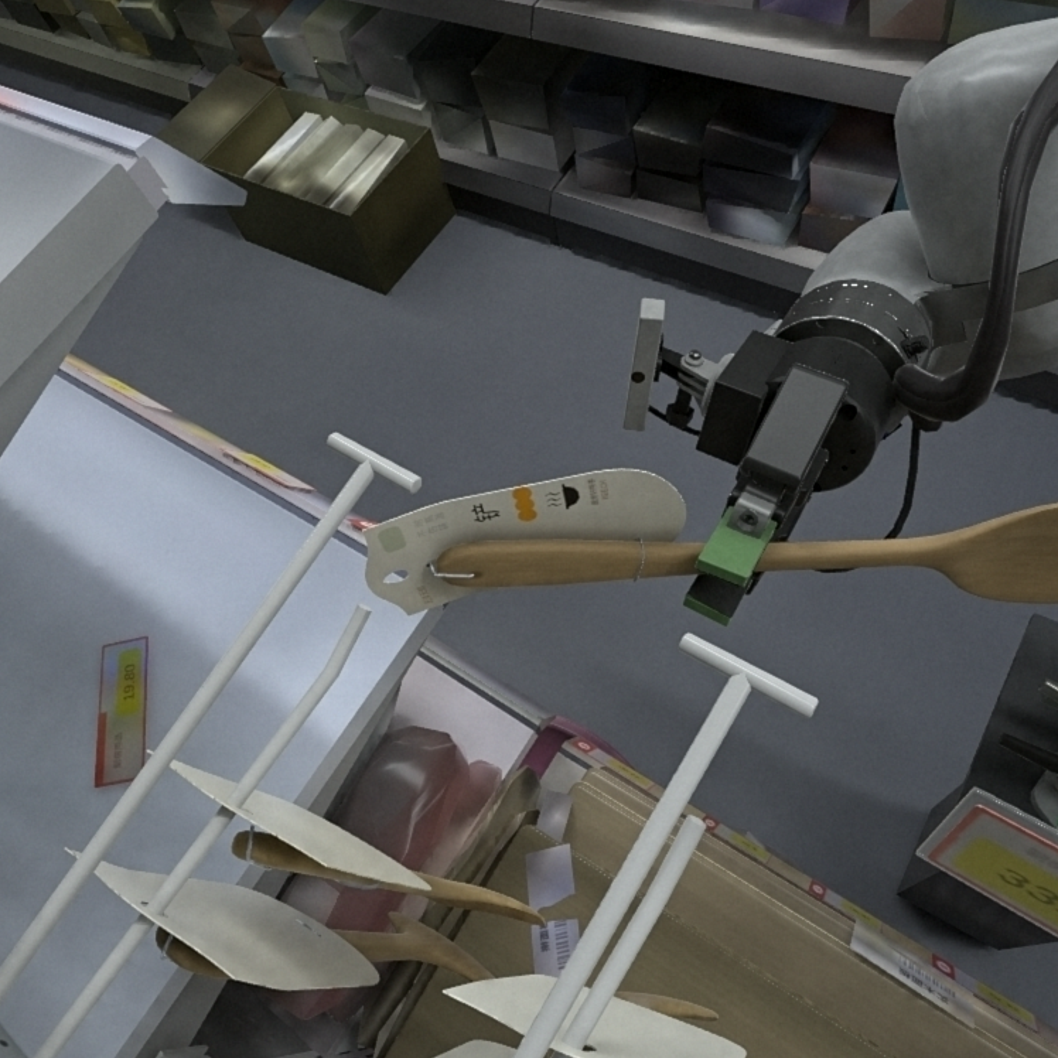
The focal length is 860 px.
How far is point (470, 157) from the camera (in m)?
1.936
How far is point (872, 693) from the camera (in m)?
1.357
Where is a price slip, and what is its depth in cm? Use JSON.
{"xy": [128, 710], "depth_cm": 57.3}
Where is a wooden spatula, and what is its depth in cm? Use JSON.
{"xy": [201, 929], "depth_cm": 27.2}
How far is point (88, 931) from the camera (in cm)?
51.1
